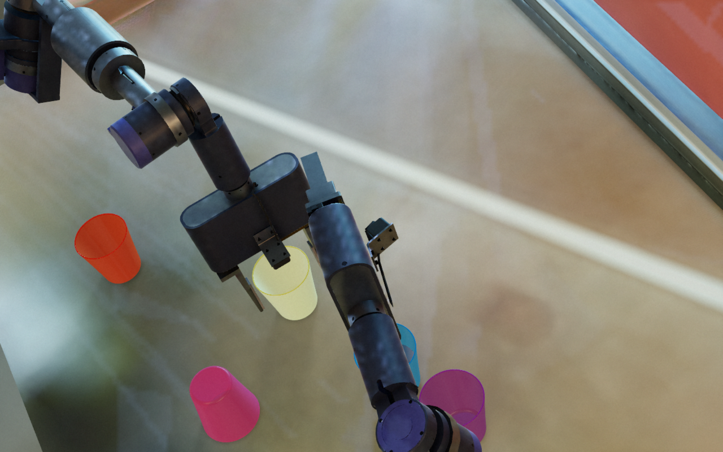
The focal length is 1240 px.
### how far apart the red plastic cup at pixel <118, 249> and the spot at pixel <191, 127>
It's about 0.39 meters.

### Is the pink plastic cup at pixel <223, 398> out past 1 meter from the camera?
yes

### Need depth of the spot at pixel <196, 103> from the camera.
Estimated at 1.39 meters.

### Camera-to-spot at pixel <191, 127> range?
About 1.40 meters.

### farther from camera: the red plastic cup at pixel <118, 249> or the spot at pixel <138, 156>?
Looks like the red plastic cup at pixel <118, 249>.

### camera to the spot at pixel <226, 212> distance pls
1.49 meters or so.

